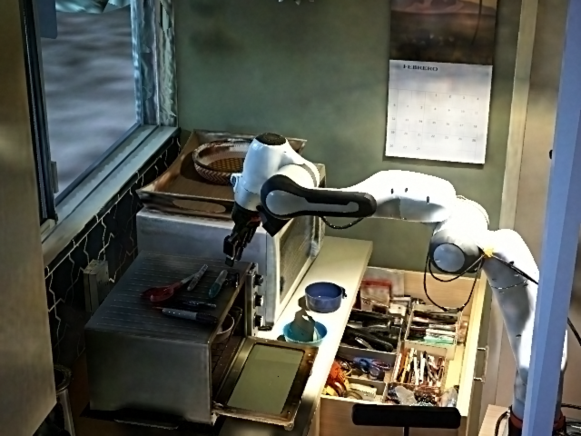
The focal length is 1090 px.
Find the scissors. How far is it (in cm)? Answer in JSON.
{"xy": [356, 360], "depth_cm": 317.8}
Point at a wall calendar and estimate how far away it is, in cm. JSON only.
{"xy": [446, 76], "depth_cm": 321.7}
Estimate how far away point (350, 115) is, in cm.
335.0
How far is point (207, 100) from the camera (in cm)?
344.0
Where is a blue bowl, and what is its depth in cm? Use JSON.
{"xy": [325, 292], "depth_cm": 315.2}
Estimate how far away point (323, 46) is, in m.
3.280
